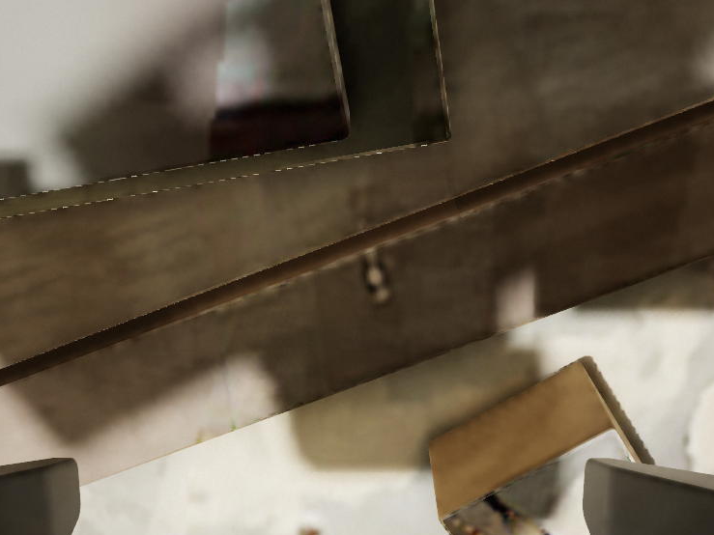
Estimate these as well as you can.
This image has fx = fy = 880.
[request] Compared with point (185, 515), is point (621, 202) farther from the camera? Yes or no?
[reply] no
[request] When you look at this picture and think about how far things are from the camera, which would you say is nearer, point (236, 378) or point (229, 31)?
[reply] point (229, 31)
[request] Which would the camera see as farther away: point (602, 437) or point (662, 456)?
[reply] point (662, 456)
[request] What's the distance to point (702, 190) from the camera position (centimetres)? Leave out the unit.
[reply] 20.9
